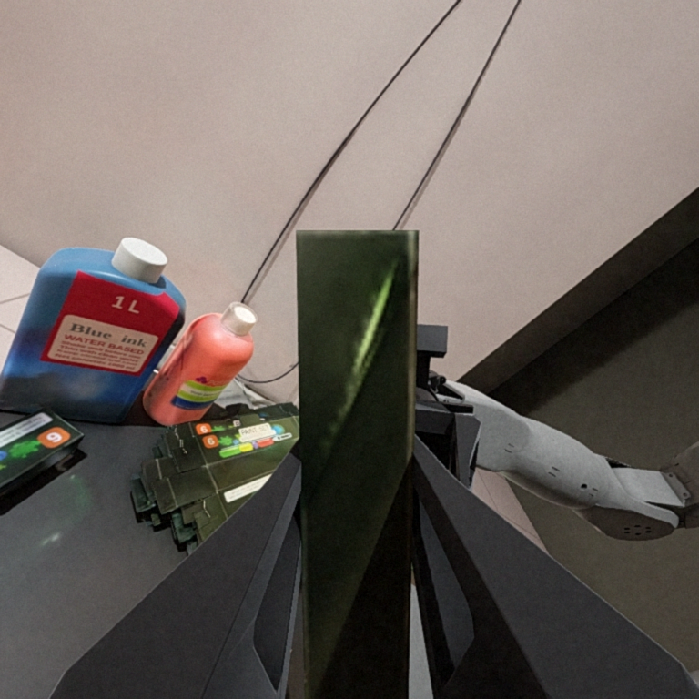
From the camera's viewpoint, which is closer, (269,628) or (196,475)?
(269,628)

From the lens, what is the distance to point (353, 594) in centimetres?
8.9

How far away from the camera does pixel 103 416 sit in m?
0.305

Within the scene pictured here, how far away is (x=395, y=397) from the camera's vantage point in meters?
0.083

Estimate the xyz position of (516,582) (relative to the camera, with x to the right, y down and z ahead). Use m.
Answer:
(0.026, 0.037, 0.044)

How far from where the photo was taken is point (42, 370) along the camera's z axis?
251 mm

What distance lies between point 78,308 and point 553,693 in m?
0.321

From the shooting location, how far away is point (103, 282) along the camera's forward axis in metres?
0.222

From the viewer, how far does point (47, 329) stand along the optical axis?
0.230m

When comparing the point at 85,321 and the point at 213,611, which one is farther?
the point at 85,321

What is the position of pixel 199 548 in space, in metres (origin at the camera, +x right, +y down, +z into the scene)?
(-0.029, 0.038, 0.054)

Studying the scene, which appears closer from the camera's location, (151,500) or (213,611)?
(213,611)

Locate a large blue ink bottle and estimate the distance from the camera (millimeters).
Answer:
(80, 355), 254 millimeters

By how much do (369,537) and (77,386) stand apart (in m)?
0.329

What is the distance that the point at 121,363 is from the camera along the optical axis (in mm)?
273

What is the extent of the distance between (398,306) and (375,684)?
12.4 centimetres

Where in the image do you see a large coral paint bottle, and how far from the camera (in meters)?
[172,402], 0.337 meters

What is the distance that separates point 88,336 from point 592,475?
0.618 meters

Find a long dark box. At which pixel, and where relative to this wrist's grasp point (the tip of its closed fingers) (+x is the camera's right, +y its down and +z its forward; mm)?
(364, 337), offset (2, -39, -27)

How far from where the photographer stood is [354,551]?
8.7cm
